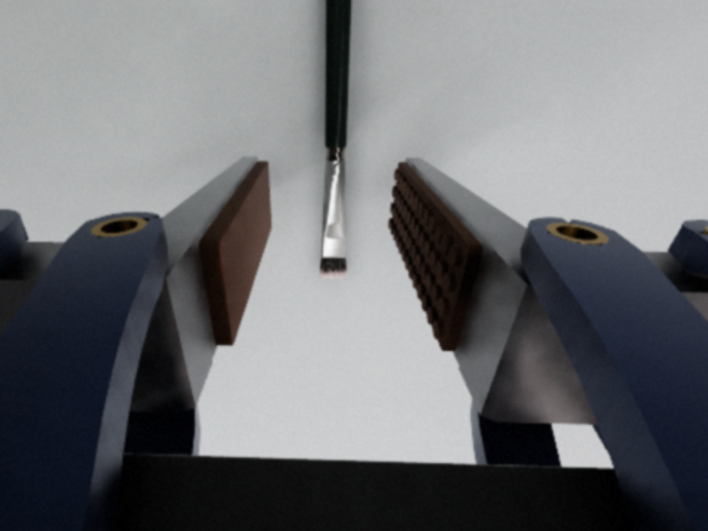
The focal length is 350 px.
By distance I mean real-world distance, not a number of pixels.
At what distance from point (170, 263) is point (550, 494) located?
0.135ft

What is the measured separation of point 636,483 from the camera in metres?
0.02

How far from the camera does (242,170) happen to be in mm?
81

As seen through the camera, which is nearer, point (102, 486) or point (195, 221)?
point (102, 486)

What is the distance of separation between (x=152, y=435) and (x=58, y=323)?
0.03 meters

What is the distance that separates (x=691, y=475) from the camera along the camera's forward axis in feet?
0.06

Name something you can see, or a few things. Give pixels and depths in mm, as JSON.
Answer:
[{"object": "makeup brush", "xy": [335, 208], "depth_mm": 122}]

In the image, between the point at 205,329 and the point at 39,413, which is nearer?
the point at 39,413

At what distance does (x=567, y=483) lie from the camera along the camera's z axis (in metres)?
0.02

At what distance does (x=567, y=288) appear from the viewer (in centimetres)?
3.3

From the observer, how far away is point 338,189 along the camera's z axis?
0.390ft

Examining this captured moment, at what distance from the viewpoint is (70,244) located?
3.3 cm

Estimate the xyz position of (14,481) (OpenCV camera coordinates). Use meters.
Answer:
(-0.015, 0.010, 0.014)

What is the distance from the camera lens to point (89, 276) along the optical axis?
1.12 inches

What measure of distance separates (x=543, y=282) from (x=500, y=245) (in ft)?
0.05

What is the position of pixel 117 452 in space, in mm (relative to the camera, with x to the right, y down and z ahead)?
(-14, 11, 18)
